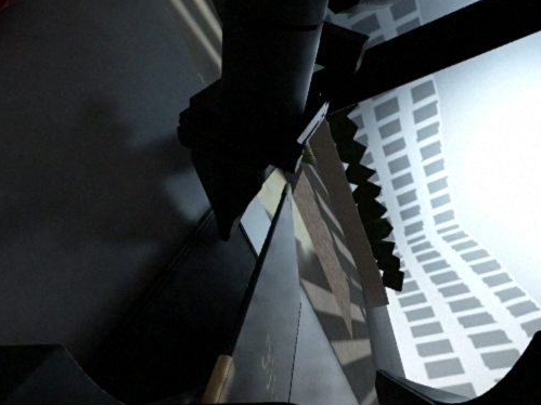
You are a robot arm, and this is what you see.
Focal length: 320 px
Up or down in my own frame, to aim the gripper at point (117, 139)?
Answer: Move the gripper up.
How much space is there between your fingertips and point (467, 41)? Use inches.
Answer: Looks like 13.4 inches.
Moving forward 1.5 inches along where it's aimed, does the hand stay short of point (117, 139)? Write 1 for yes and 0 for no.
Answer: 1
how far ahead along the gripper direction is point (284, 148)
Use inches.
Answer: That'd be 3.3 inches.
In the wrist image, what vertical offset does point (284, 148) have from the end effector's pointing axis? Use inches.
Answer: 3.5 inches up in the wrist view.
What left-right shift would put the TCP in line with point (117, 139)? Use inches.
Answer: 4.3 inches to the left, approximately.
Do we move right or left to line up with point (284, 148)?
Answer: For point (284, 148), it's left.
